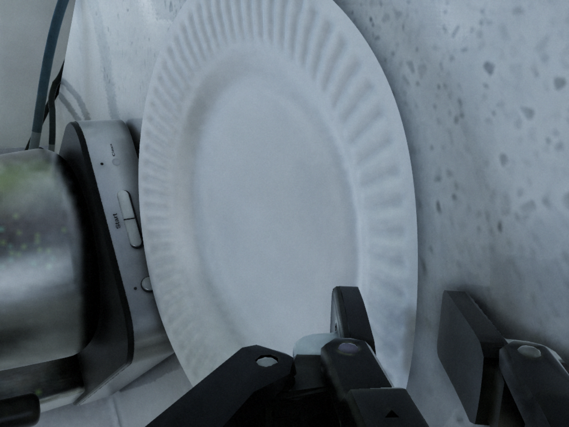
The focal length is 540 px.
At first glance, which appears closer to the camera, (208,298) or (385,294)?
(385,294)

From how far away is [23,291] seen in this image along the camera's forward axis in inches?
12.86

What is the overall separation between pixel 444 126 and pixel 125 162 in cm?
25.9

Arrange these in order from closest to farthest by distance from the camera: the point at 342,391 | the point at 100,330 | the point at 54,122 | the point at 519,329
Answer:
the point at 342,391, the point at 519,329, the point at 100,330, the point at 54,122

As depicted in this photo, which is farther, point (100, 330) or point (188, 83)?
point (100, 330)

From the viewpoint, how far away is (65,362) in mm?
453

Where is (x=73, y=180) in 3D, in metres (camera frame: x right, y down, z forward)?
(-0.142, -0.022, 0.363)

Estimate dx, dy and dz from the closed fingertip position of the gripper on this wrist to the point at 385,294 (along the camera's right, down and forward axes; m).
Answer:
(-0.001, -0.006, 0.003)

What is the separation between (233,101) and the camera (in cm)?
25.7

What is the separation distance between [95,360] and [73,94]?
10.03 inches

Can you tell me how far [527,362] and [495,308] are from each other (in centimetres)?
3.8

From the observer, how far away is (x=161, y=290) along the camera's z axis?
1.081 feet

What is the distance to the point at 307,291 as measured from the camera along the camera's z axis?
8.87 inches

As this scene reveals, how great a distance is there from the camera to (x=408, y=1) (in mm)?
162

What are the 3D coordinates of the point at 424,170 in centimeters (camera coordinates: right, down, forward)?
(4.3, -1.3, 16.6)

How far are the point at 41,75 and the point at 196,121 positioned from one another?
0.846 ft

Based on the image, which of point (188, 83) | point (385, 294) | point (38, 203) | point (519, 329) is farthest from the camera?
point (38, 203)

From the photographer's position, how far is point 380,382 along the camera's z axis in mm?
105

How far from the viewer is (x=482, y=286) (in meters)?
0.154

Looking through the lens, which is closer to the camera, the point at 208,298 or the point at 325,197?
the point at 325,197

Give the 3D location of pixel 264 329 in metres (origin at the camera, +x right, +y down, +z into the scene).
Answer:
(-0.010, 0.056, 0.261)

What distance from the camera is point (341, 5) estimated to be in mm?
187

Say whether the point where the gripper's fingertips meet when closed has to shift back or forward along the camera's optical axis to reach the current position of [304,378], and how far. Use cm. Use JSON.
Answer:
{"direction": "back", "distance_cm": 4.8}

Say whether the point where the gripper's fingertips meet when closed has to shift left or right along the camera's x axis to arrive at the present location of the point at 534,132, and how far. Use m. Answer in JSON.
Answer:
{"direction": "right", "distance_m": 0.030}

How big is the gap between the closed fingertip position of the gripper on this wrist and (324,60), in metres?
0.087

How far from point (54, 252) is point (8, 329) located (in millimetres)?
54

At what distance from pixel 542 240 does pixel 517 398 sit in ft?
0.153
